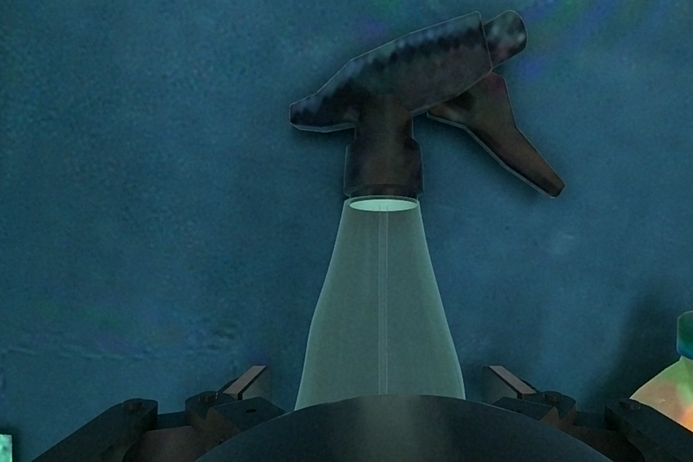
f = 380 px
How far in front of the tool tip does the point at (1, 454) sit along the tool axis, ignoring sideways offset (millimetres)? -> 12
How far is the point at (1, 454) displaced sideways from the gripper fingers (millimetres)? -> 168 to the left
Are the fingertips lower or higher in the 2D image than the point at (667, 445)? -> higher
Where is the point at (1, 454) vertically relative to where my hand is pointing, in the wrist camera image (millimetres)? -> 34 down
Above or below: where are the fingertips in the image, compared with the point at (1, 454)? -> above
